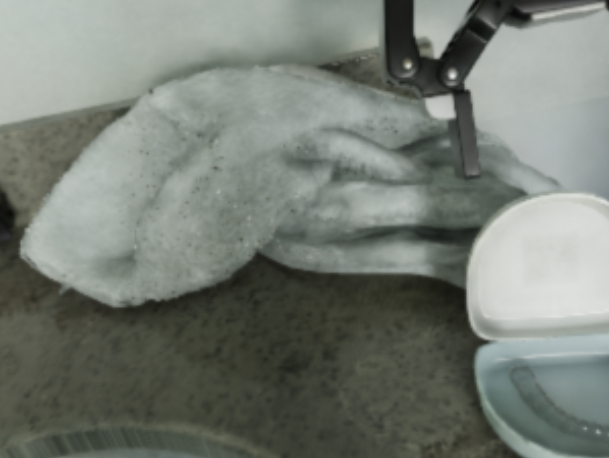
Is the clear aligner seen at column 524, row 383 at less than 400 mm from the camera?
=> yes
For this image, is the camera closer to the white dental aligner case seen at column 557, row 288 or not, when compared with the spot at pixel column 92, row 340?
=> yes
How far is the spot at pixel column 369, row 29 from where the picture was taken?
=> roughly 474 mm
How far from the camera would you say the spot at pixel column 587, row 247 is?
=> roughly 292 mm
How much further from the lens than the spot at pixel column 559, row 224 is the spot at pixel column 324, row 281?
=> roughly 90 mm
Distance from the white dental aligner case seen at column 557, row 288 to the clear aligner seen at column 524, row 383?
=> roughly 49 mm
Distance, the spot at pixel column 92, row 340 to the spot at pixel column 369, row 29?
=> roughly 291 mm
